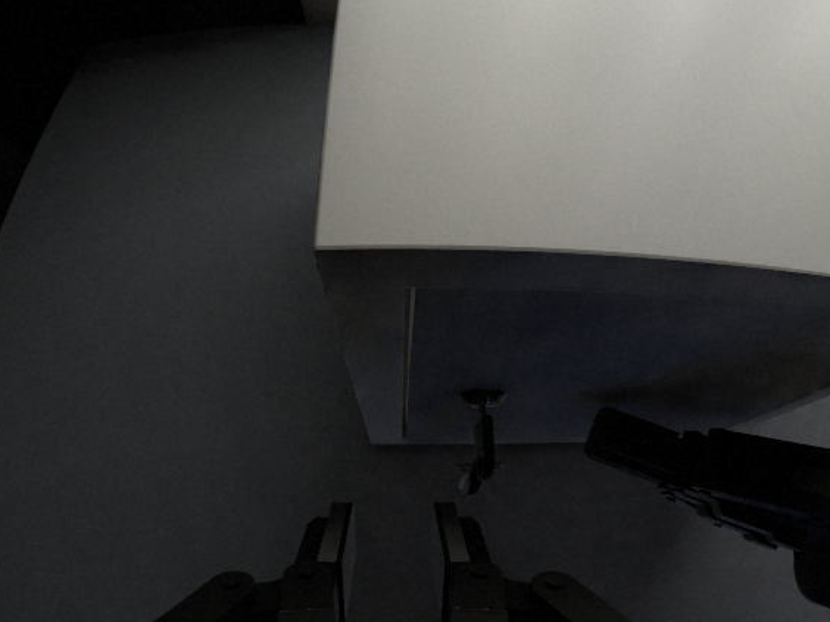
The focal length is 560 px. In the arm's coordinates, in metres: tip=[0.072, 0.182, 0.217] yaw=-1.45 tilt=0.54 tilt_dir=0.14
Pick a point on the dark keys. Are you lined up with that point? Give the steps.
Dark keys: at (480, 460)
Going straight down, the gripper lands at: (396, 535)
Offset right in the image: about 0.036 m
Offset up in the image: about 0.030 m
Image right, in the arm's axes = (cos(yaw), sin(yaw)) = (cos(-1.45), sin(-1.45)) = (0.121, -0.993)
Image up, in the arm's axes = (-sin(yaw), cos(yaw)) = (0.993, 0.121)
Move = offset right * image right + offset up * image up = 0.036 * (0.121, -0.993) + 0.030 * (0.993, 0.121) = (0.034, -0.032) m
Goal = tip + move = (0.072, 0.182) + (0.034, -0.032) = (0.106, 0.150) m
Length of the move = sqrt(0.034^2 + (-0.032)^2) = 0.047 m
Lined up (within 0.02 m)? 0.047 >= 0.02, so no
